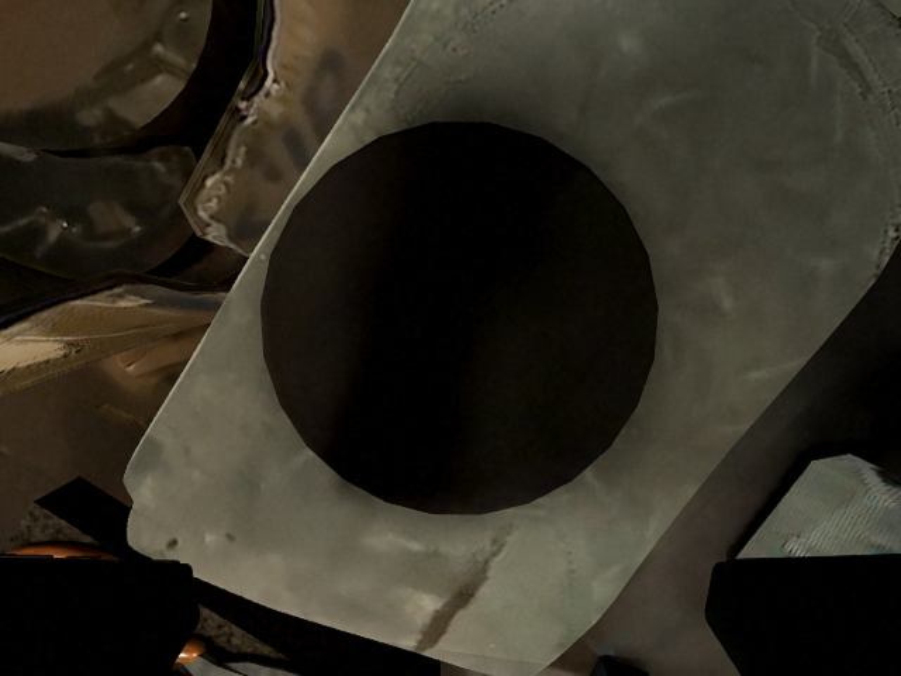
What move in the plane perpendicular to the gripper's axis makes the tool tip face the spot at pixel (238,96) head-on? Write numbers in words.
Left eleven centimetres, up twelve centimetres.
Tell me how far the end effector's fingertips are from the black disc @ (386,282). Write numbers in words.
Five centimetres.
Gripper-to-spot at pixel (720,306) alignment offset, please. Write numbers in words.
Right six centimetres, up three centimetres.
